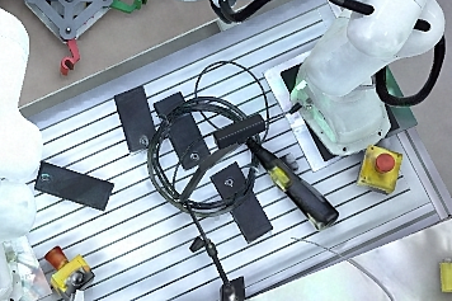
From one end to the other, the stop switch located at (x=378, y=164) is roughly 0.1m.
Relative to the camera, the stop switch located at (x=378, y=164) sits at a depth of 4.5m.
